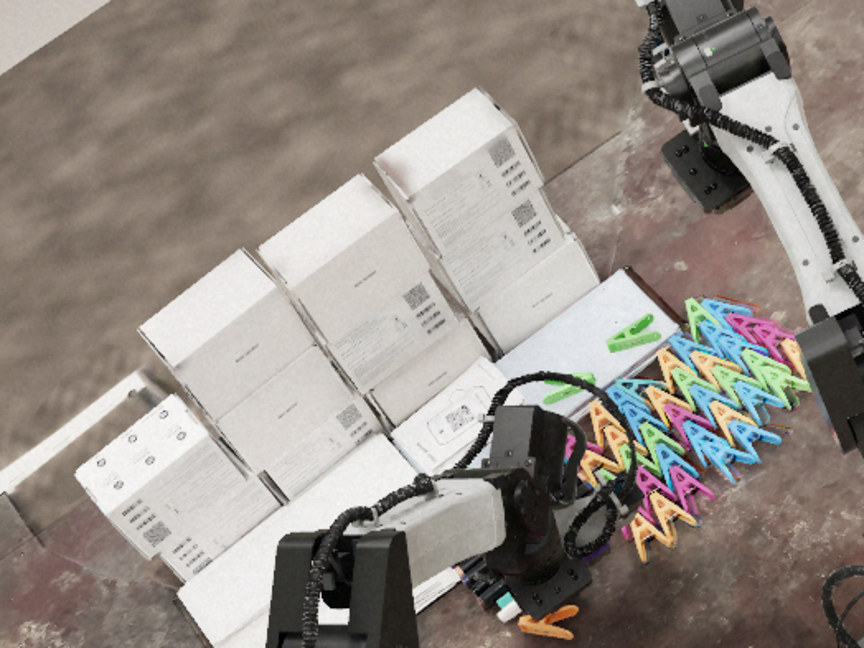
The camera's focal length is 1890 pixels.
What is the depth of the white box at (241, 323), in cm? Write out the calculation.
Physical size ~ 13.0 cm
Edge pixels: (174, 376), (283, 290)
Size in the image = sqrt((283 - 174)**2 + (376 - 290)**2) = 139 px
Depth = focal length * physical size / size in the image = 1890 * 13.0 / 139 = 176.8 cm
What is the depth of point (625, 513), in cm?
165.9
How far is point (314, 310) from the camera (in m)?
1.797
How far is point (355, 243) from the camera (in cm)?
177.8
